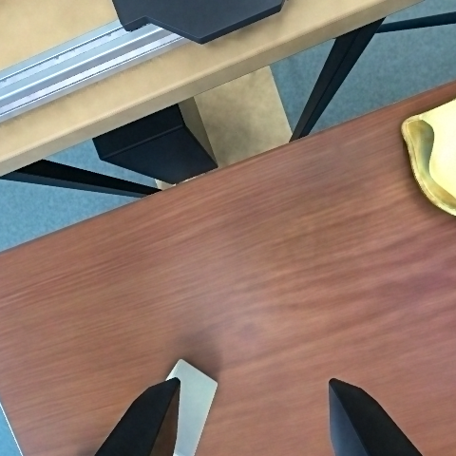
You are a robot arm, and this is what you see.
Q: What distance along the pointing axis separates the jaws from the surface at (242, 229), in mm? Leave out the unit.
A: 94
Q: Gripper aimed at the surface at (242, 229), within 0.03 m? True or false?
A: false
